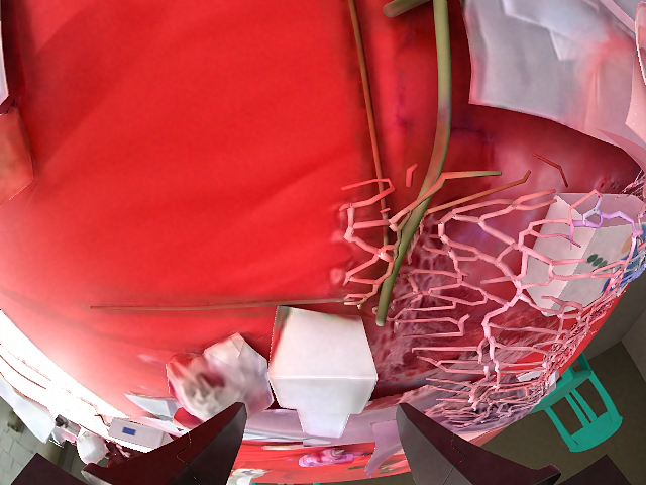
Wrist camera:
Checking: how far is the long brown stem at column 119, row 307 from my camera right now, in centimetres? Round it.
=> 15 cm.
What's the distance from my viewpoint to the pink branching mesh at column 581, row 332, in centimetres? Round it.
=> 9 cm.
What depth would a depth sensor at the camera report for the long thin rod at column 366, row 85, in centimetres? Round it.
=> 9 cm.
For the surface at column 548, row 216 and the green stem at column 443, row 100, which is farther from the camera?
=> The surface at column 548, row 216.
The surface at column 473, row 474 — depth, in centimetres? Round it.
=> 5 cm.
